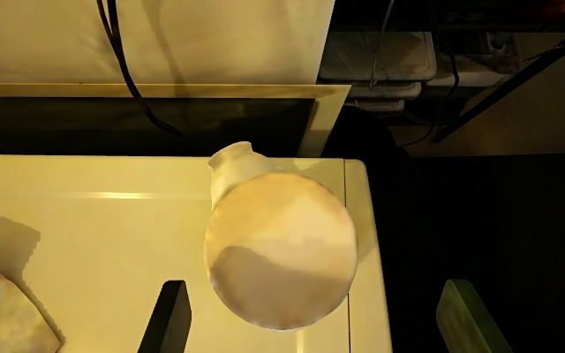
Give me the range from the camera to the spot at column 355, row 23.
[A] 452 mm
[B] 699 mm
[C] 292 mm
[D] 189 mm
[B]
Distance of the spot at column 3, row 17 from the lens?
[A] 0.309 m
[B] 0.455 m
[A]
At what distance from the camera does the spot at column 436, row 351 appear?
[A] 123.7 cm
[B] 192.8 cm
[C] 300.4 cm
[A]
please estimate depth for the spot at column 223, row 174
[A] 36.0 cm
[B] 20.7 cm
[B]
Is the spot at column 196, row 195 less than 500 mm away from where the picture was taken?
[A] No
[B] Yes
[B]
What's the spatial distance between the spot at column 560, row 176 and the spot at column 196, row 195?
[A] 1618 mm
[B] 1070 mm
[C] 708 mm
[A]
